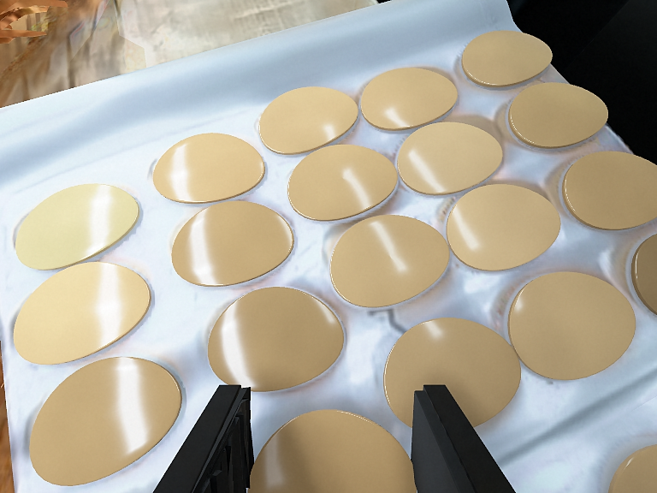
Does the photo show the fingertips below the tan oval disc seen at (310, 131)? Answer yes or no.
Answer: Yes.
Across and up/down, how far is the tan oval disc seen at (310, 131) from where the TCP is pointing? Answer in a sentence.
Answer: That's 9 millimeters left and 99 millimeters up.
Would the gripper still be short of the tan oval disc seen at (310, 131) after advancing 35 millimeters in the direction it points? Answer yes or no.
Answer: yes
